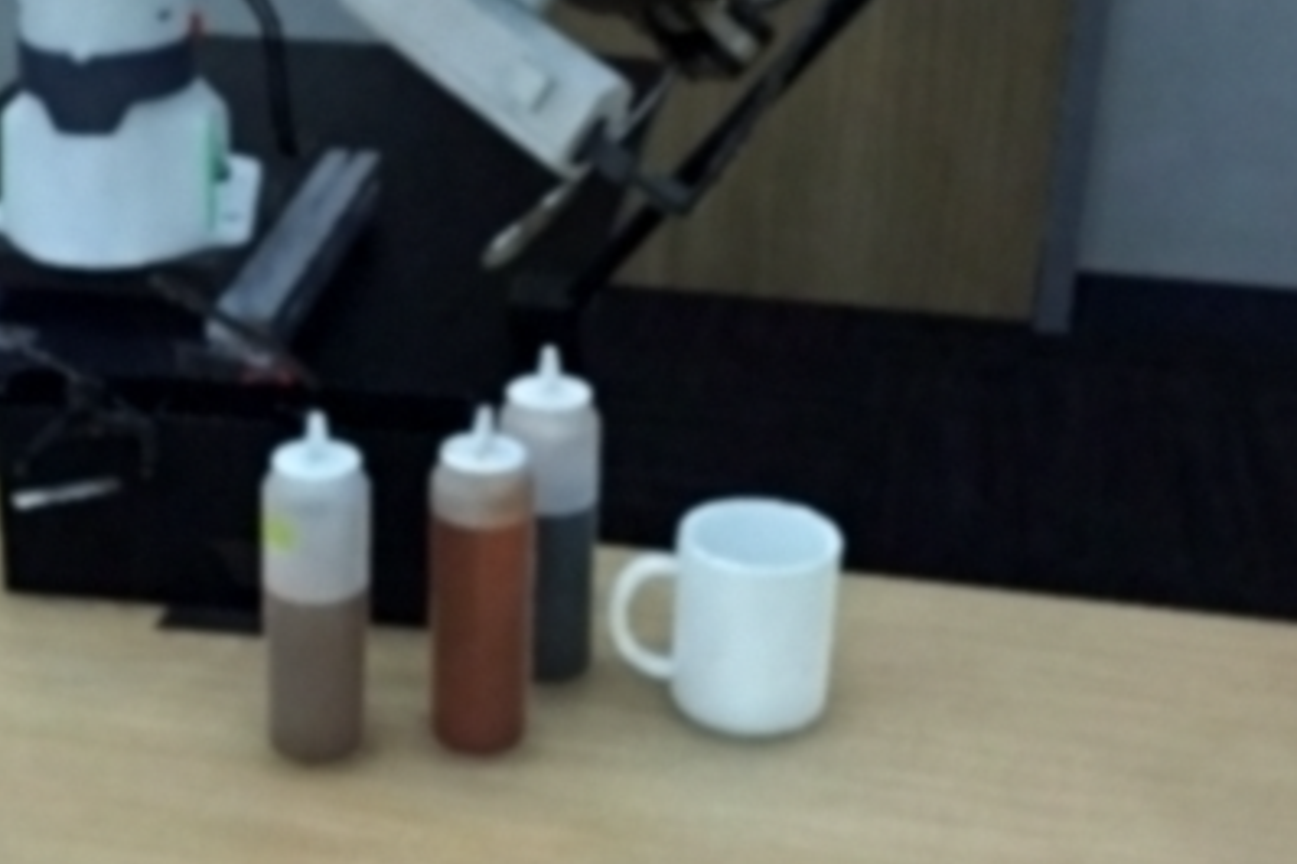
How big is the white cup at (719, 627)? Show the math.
Physical size ≈ 11.2 cm
Endpoints: (709, 726), (732, 502)
Size in pixels = sqrt((732 - 709)^2 + (726 - 502)^2) = 225 px
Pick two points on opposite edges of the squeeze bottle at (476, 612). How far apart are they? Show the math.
Physical size ≈ 4.7 cm
Endpoints: (430, 612), (531, 612)
Size in pixels = 531 - 430 = 101 px
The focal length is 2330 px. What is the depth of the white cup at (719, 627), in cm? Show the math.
Distance from the camera = focal length * physical size / size in pixels = 2330 * 11.2 / 225 = 116.0 cm
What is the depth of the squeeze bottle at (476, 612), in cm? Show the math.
Distance from the camera = focal length * physical size / size in pixels = 2330 * 4.7 / 101 = 108.4 cm
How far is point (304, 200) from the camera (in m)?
1.705
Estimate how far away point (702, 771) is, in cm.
110.4
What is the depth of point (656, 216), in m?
1.521
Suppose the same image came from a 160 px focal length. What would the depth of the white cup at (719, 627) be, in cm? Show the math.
Distance from the camera = focal length * physical size / size in pixels = 160 * 11.2 / 225 = 8.0 cm
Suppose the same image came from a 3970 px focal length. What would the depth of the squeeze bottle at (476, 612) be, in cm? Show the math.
Distance from the camera = focal length * physical size / size in pixels = 3970 * 4.7 / 101 = 184.7 cm
